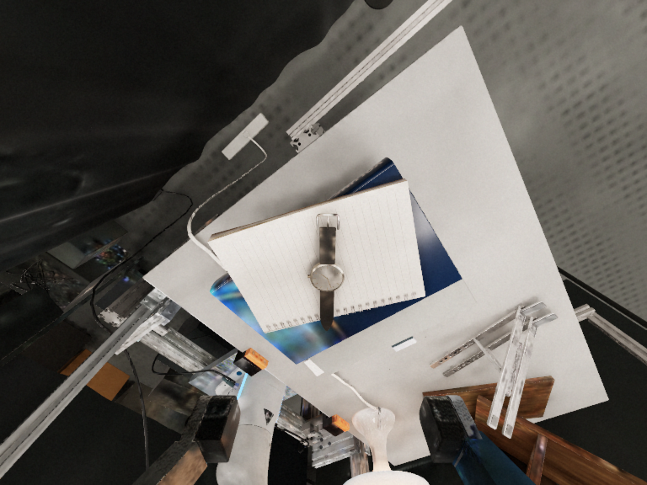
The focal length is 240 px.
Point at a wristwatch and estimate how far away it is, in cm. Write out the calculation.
Pixel: (323, 278)
Edge pixels: (311, 271), (343, 271)
Apparent size = 343 - 311 = 32 px
Physical size ≈ 3.2 cm
Depth = focal length × physical size / apparent size = 240 × 3.2 / 32 = 24.0 cm
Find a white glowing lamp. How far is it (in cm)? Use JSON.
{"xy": [367, 418], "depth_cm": 60.9}
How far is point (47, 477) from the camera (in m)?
0.76
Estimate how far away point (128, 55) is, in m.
0.35
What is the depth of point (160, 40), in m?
0.38
